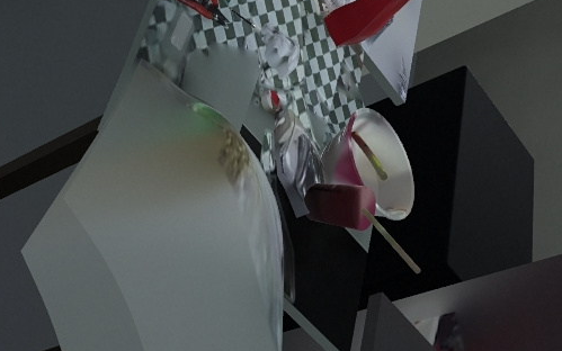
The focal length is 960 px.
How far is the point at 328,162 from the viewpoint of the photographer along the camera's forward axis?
1.920 meters

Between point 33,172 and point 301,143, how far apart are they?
51.8 cm

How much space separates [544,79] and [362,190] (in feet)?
7.037

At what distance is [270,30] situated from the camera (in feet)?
6.394

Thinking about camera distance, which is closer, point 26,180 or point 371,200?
point 26,180

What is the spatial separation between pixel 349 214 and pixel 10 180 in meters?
0.611

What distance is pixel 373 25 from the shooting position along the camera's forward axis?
2.148 metres

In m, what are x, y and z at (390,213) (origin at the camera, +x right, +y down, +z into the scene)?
(0.223, 0.077, 1.953)

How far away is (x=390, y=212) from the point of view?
1962 millimetres

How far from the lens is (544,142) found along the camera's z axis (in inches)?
135.56

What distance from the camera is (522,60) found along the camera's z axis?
386.6 cm

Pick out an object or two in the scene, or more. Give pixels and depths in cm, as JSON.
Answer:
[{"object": "red paper carrier bag", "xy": [360, 27], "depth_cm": 213.1}]

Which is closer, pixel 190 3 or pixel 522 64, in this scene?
pixel 190 3

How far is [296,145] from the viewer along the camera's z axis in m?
1.865

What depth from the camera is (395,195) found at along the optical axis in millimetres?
2014

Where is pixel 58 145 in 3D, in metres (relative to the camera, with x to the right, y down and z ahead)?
(-0.379, -0.051, 1.624)

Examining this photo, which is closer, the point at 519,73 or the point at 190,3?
the point at 190,3

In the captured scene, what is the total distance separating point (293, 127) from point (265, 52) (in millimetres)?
167
